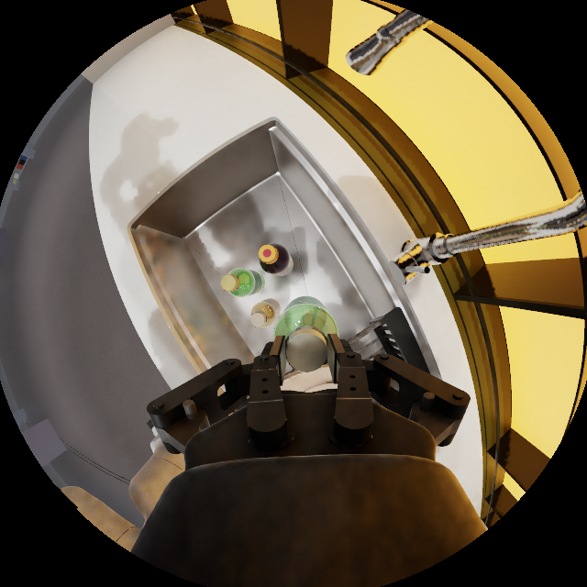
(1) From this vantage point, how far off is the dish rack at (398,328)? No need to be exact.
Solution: 14 inches.
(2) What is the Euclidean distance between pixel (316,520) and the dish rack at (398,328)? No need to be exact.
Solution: 16 inches.
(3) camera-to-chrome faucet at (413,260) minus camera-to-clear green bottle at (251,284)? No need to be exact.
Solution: -7 inches.
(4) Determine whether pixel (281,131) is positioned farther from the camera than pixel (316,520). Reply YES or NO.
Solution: YES.
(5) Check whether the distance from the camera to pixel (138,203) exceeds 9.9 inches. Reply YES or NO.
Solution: YES.
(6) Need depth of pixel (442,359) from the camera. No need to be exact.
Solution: 13 inches.
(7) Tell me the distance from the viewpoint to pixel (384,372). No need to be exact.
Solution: 4 inches.
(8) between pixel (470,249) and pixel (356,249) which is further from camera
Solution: Pixel (356,249).
